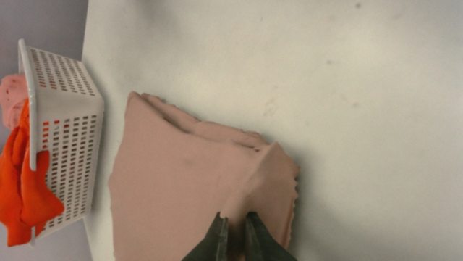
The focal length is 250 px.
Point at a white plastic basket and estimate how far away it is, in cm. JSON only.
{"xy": [79, 105], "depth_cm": 40.0}
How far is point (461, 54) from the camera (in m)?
0.096
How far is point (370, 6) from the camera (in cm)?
11.9
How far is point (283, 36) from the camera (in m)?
0.157
